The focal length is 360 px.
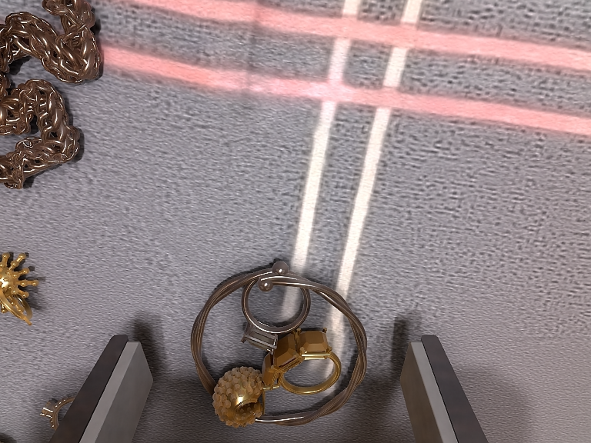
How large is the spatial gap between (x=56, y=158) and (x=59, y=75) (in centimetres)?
2.0

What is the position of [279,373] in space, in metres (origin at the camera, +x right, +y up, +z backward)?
(-0.005, -0.046, -0.109)

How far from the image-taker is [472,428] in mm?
75

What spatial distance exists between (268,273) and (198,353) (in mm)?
35

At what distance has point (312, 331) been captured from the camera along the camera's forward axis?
0.353 ft

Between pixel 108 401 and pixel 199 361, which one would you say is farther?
pixel 199 361

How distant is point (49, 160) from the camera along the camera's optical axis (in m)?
0.089

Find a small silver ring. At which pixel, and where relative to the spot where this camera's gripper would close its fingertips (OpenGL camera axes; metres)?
(53,408), offset (-0.072, -0.022, -0.017)

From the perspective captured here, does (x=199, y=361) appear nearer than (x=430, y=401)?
No

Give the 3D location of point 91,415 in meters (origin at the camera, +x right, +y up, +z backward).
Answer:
(-0.043, -0.041, -0.078)

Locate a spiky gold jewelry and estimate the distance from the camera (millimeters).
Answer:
(5, 289), 99 millimeters

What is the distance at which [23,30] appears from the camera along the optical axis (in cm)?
8.1

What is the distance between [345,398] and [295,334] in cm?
2.6

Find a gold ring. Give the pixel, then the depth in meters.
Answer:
[316,340], 0.105 meters

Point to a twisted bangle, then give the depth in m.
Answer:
[278, 276], 0.096 m

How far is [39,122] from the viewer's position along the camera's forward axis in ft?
0.286

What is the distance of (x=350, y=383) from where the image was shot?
0.111 meters

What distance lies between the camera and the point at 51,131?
3.49 inches

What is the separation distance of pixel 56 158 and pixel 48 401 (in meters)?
0.081

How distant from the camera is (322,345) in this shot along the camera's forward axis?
0.103 metres

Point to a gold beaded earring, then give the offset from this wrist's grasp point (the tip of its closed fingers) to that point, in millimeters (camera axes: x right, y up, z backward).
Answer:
(239, 390), offset (-11, -10, -5)
